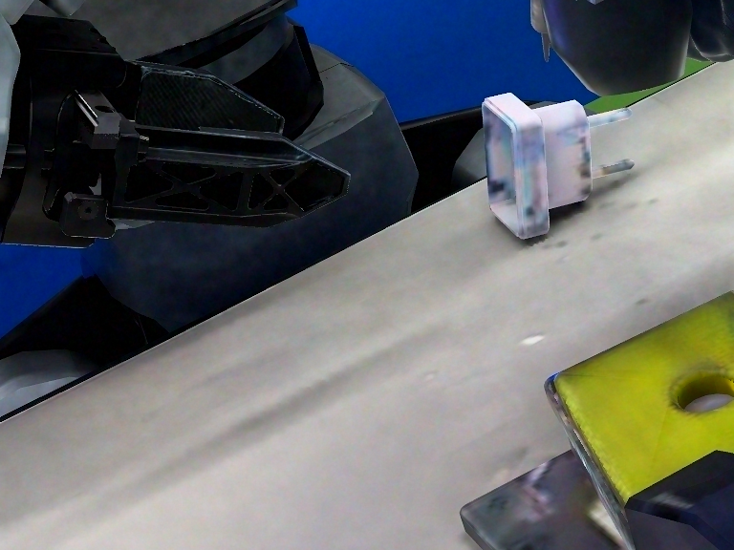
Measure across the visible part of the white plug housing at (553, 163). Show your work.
Physical size ≈ 5.0 cm
Endpoints: (486, 166), (633, 161)
Apparent size = sqrt((633 - 486)^2 + (166 - 161)^2) = 147 px
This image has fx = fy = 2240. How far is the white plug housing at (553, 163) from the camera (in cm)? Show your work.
Distance from the camera = focal length * physical size / apparent size = 2240 * 5.0 / 147 = 76.2 cm
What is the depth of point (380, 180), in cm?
86.9
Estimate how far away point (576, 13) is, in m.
0.615
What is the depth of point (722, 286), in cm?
69.5
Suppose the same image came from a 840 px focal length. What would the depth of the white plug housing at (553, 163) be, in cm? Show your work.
Distance from the camera = focal length * physical size / apparent size = 840 * 5.0 / 147 = 28.6 cm
